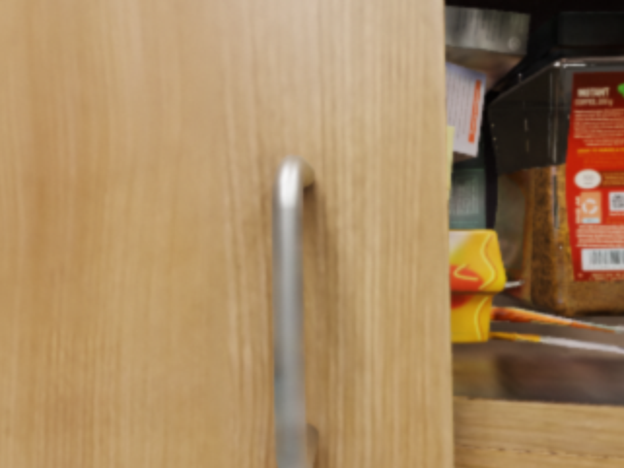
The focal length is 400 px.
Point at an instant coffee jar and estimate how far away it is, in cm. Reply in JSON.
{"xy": [613, 127], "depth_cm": 29.0}
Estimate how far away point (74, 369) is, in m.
0.165
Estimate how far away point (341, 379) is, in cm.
14.6
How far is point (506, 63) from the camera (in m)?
0.308
